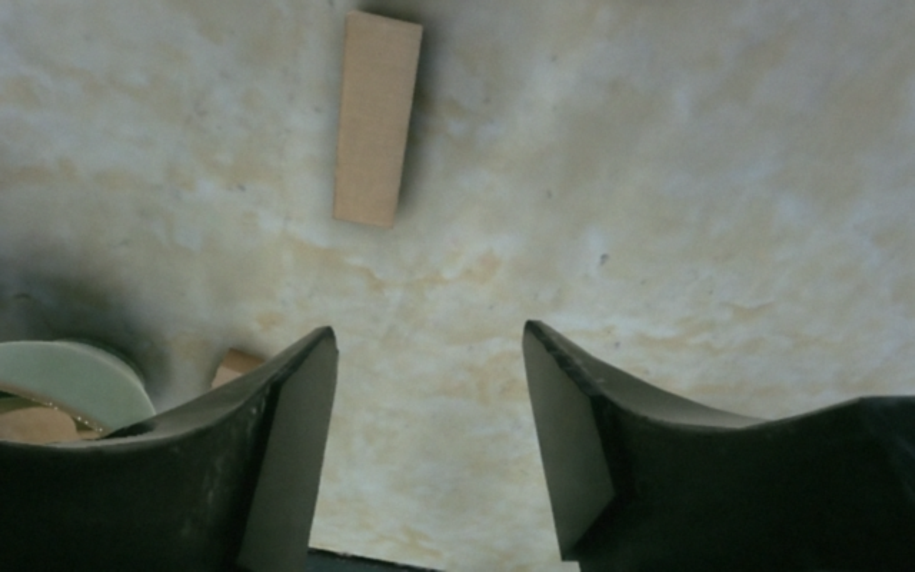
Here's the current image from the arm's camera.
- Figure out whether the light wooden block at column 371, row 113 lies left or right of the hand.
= left
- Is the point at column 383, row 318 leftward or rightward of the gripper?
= left
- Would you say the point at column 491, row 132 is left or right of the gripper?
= right
